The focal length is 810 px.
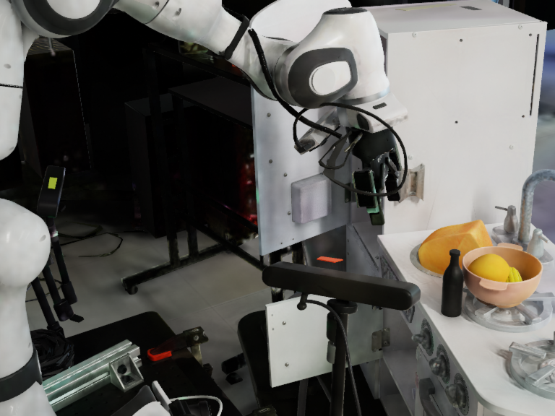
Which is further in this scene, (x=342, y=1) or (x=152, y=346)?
(x=342, y=1)

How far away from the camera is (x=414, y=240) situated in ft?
4.963

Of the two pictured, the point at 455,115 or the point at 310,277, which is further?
the point at 455,115

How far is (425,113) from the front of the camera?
1.459 metres

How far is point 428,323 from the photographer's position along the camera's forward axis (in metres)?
1.289

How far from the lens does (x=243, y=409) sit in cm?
245.8

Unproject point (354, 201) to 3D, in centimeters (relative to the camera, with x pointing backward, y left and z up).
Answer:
(-178.0, -16.8, 1.3)

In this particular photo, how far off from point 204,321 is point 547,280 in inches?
68.30

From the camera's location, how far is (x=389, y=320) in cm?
162.1

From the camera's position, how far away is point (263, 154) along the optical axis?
1.595 m

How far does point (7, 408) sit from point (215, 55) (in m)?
0.596

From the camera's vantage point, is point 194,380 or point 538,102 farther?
point 538,102

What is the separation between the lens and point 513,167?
153.0 centimetres

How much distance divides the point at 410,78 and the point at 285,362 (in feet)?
1.909

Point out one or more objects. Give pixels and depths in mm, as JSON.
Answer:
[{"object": "tap knob", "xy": [536, 243], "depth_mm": 1388}]

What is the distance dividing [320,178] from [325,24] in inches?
20.75

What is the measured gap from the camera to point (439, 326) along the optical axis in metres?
1.239

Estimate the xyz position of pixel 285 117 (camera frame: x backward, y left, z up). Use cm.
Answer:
(-160.1, -1.5, 17.9)
